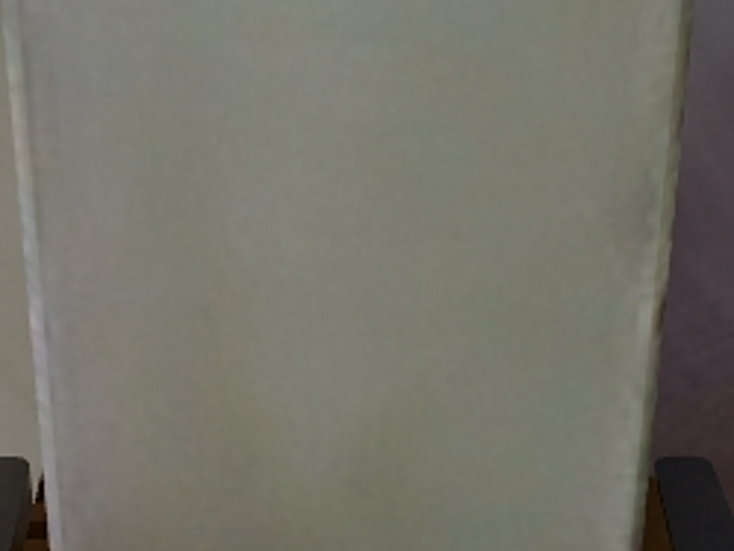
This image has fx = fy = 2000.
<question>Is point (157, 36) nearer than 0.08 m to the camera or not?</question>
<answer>No.</answer>
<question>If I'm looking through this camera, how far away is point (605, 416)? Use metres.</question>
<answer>~0.118 m.</answer>
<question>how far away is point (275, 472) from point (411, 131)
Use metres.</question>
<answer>~0.024 m.</answer>
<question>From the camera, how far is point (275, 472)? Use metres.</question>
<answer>~0.120 m.</answer>
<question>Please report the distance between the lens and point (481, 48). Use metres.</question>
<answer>~0.106 m.</answer>
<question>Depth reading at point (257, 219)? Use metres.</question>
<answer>~0.111 m.</answer>
